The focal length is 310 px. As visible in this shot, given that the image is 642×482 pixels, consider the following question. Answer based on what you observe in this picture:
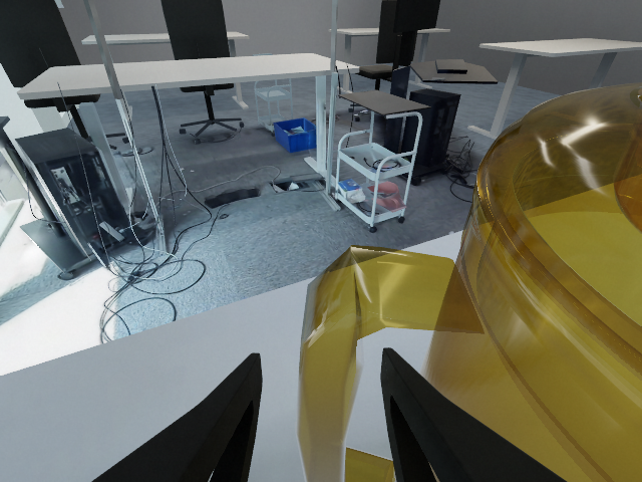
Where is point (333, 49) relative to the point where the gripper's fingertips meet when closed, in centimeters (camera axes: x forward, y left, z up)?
(148.6, -6.4, 101.6)

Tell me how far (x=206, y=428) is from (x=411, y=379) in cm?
5.0

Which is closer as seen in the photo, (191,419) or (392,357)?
(191,419)

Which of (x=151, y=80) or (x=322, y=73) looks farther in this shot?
(x=322, y=73)

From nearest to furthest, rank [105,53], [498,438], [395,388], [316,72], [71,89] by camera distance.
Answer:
[498,438]
[395,388]
[105,53]
[71,89]
[316,72]

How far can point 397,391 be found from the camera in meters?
0.086

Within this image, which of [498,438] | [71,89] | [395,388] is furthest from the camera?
[71,89]

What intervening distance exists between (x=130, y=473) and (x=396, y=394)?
0.063 meters

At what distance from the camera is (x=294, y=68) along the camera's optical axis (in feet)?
5.729

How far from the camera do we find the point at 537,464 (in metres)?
0.051

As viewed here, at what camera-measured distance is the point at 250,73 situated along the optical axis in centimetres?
161.8

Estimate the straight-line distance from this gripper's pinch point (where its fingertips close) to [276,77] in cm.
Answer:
176.9

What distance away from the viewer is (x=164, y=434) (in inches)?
2.49

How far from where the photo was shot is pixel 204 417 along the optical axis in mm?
69

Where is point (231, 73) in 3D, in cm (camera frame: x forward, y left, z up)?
(161.6, 46.3, 86.1)

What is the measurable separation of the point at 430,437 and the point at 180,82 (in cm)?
173.5

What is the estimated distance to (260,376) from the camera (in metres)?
0.108

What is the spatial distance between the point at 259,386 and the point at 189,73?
73.89 inches

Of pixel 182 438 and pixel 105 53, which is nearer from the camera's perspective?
pixel 182 438

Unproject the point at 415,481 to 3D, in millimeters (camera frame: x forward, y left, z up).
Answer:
(82, -25, -63)

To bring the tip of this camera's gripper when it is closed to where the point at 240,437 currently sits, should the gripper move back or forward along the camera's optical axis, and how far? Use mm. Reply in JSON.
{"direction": "back", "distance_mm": 17}

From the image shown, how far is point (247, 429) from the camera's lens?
0.307ft

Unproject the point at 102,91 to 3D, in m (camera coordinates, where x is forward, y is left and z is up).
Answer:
(1.359, 0.946, 0.646)

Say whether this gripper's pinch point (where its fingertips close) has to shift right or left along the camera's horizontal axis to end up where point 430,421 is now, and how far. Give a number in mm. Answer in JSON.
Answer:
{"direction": "right", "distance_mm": 22}

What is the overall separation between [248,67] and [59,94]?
900mm

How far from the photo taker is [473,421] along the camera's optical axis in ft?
0.207
